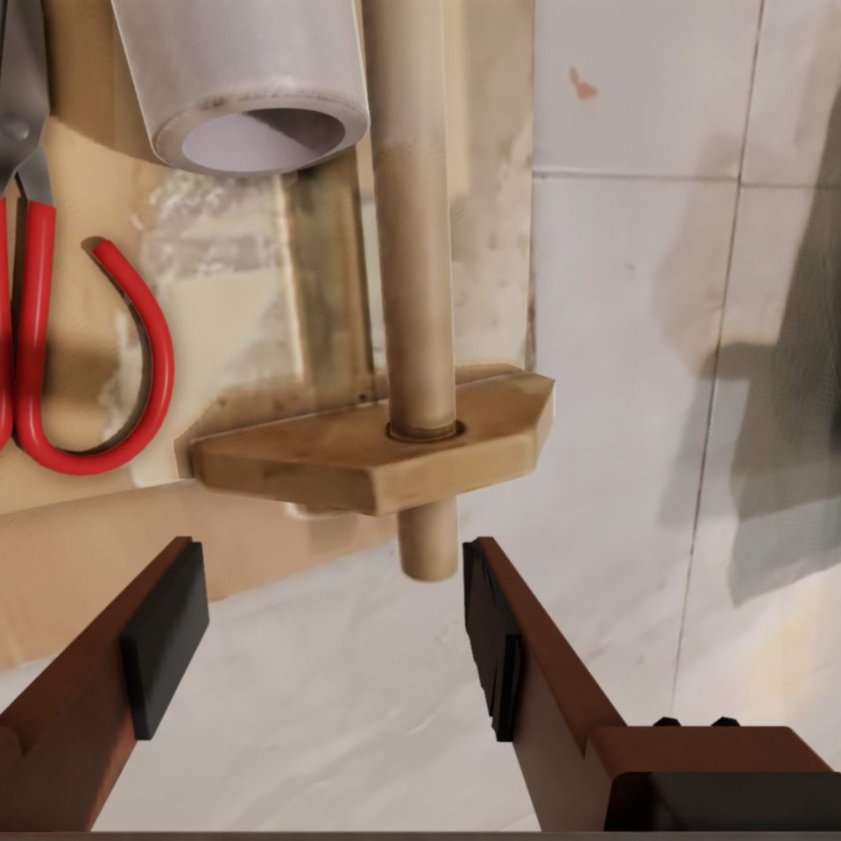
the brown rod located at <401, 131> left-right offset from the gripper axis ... 2.1 centimetres right.
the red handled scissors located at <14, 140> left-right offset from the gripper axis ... 11.8 centimetres left.
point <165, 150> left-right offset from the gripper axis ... 5.9 centimetres left.
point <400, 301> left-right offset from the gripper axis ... 2.2 centimetres right.
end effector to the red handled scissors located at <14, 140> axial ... 7.5 centimetres.
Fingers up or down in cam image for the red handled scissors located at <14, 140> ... Up.
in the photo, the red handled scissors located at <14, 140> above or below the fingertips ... Above.
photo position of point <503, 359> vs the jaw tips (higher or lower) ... Higher.
